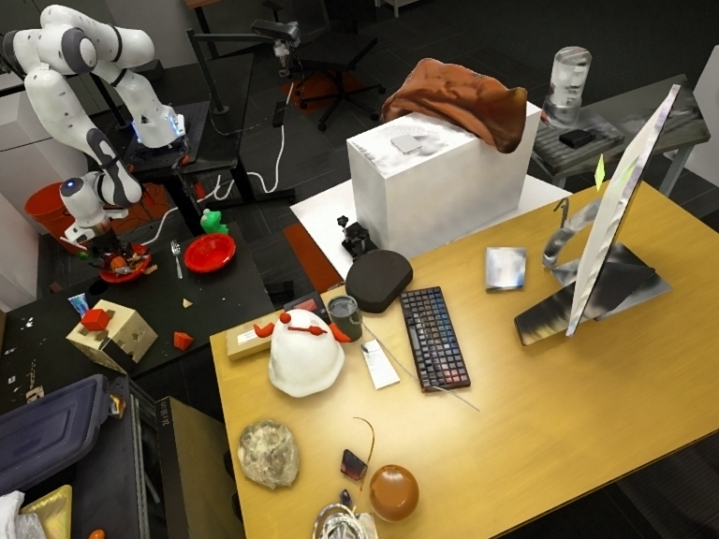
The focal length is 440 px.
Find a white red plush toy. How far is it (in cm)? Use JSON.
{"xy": [303, 346], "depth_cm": 104.6}
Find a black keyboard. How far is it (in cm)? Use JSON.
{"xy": [419, 311], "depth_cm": 125.2}
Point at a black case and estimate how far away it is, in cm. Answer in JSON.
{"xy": [369, 276], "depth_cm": 130.8}
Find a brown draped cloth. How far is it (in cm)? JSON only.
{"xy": [464, 107], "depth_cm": 128.3}
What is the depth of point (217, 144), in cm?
171.3
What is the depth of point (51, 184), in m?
2.721
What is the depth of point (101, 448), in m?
1.067
